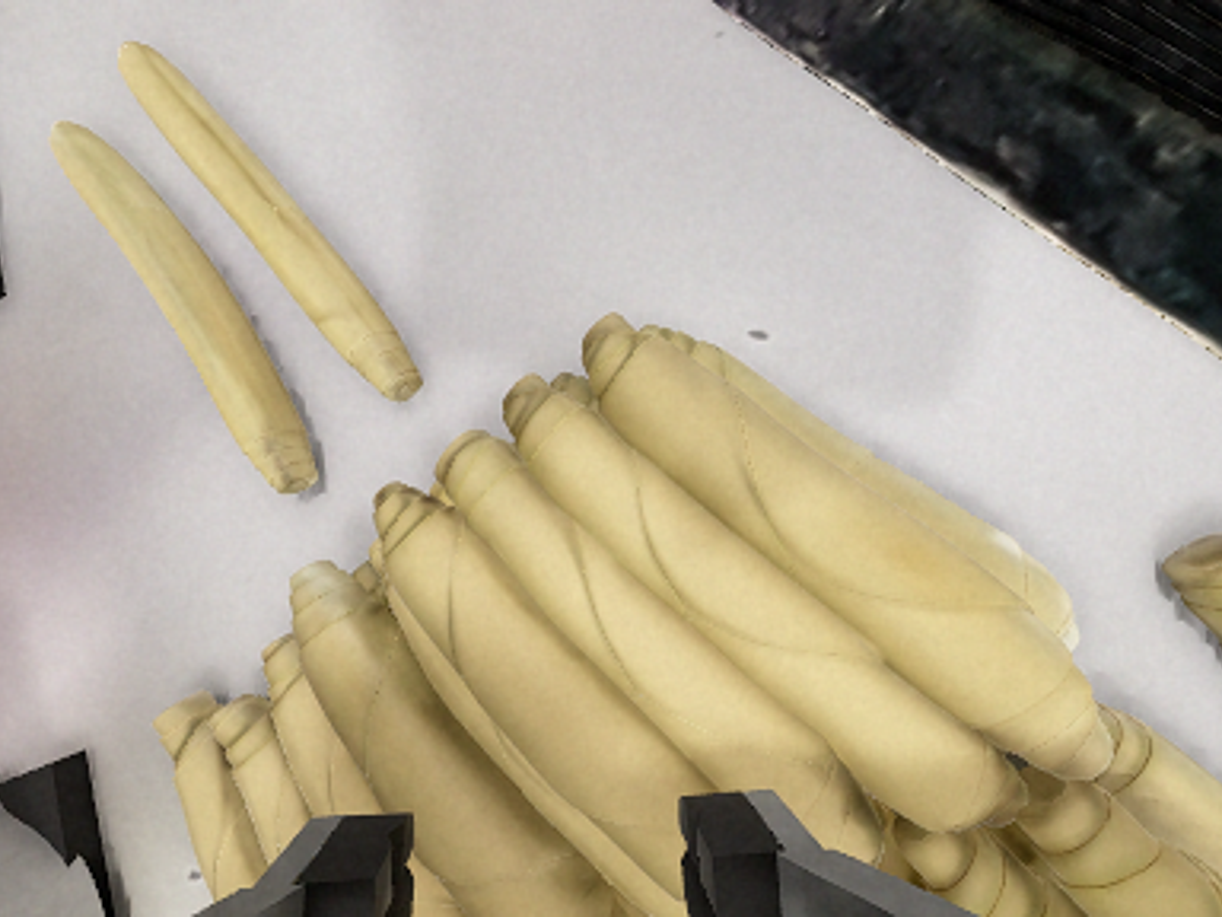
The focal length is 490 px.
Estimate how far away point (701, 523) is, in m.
0.150
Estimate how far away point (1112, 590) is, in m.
0.166
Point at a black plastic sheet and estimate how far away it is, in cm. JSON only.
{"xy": [1172, 167], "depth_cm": 17.1}
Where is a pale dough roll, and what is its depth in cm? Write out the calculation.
Pixel: (914, 628)
Edge pixels: (810, 594), (887, 498)
Apparent span = sqrt((887 - 810)**2 + (594 - 498)**2) = 123 px
Real span ~ 3.6 cm
Distance from the camera = focal length * real span / apparent span = 490 * 3.6 / 123 = 14.3 cm
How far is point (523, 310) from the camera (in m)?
0.229
